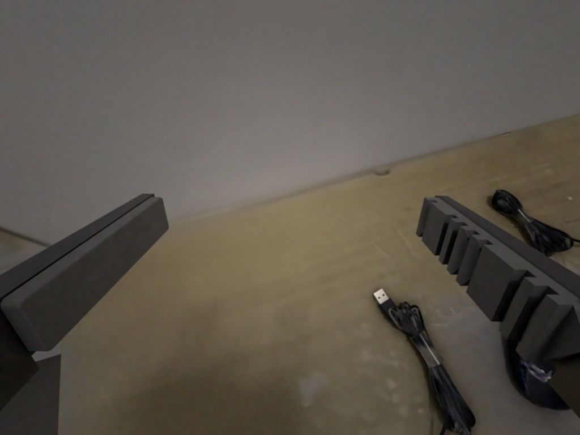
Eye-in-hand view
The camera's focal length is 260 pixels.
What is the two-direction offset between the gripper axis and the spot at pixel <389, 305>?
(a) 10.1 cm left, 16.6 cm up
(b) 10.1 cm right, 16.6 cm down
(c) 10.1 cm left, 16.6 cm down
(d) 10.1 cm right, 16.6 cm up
b
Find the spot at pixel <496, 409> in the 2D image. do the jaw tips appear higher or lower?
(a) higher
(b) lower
a
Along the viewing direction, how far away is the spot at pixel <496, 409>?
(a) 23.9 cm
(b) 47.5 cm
a
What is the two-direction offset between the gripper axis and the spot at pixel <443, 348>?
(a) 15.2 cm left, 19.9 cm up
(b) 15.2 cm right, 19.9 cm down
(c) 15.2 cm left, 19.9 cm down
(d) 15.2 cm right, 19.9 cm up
b
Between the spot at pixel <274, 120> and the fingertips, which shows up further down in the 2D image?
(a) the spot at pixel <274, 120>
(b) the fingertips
b
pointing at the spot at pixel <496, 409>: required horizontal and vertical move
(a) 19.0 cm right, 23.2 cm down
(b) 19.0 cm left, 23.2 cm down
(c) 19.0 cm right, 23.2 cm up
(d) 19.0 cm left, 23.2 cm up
a
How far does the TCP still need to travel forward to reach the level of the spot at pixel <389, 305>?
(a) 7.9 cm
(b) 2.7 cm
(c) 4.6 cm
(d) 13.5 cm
d
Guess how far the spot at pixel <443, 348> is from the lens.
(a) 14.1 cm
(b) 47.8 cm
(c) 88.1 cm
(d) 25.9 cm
d
